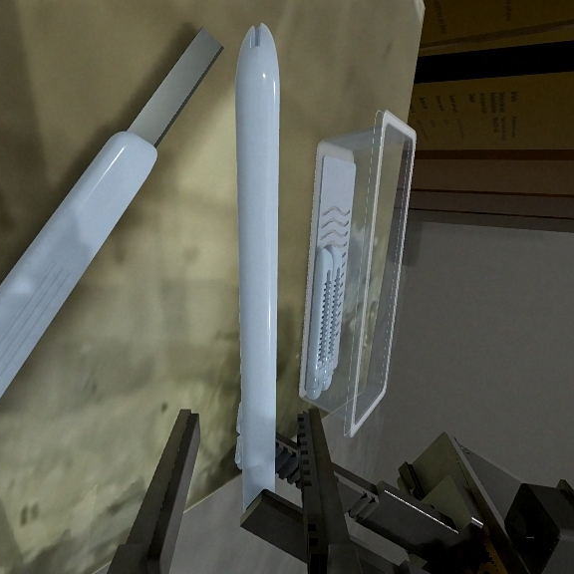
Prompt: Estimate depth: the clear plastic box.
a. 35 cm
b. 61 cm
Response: a. 35 cm

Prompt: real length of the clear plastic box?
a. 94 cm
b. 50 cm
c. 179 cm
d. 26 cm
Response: d. 26 cm

